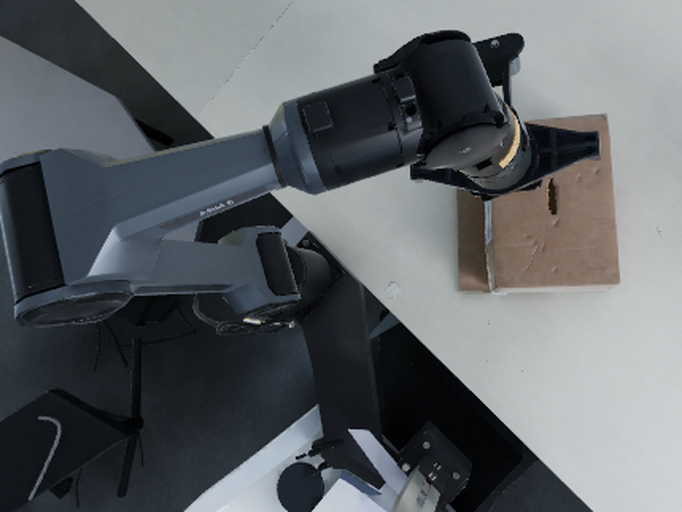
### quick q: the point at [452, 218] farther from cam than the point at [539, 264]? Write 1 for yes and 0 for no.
1

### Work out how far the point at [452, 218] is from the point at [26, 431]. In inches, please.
48.0

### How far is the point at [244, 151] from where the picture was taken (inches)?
11.2

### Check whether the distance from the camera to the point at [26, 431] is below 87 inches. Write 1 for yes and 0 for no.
1

